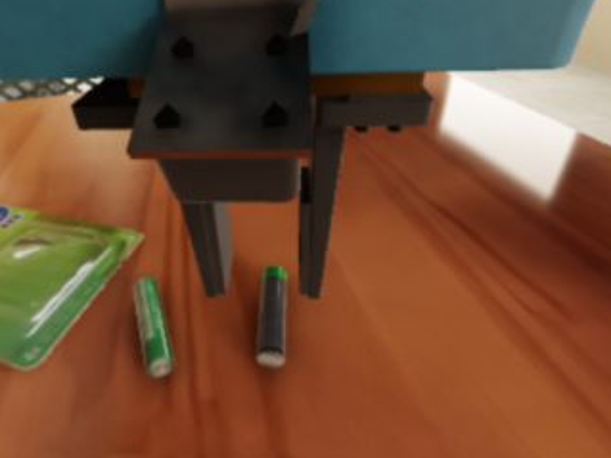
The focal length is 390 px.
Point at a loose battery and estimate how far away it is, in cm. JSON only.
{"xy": [267, 320], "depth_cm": 14.8}
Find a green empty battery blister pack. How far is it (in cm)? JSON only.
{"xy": [23, 278], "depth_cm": 17.0}
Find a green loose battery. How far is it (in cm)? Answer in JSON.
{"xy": [156, 366], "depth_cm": 13.8}
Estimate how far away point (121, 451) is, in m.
0.122
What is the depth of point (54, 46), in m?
0.081
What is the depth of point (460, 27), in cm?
7.6
